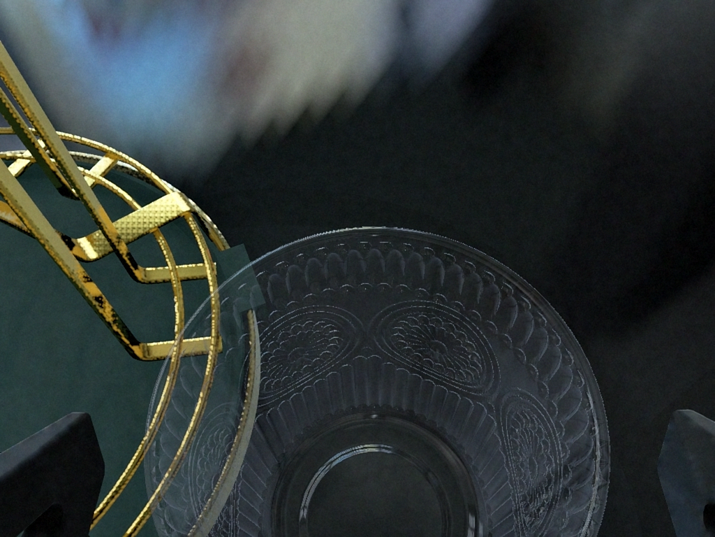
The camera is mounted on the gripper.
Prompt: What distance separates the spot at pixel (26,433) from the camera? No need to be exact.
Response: 20 centimeters

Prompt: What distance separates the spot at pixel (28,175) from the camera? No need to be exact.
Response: 26 centimeters

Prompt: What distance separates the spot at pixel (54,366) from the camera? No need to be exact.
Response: 22 centimeters

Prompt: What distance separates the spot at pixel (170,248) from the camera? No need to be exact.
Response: 24 centimeters

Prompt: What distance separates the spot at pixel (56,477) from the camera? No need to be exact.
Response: 10 centimeters

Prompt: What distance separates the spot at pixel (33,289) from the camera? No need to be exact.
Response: 23 centimeters

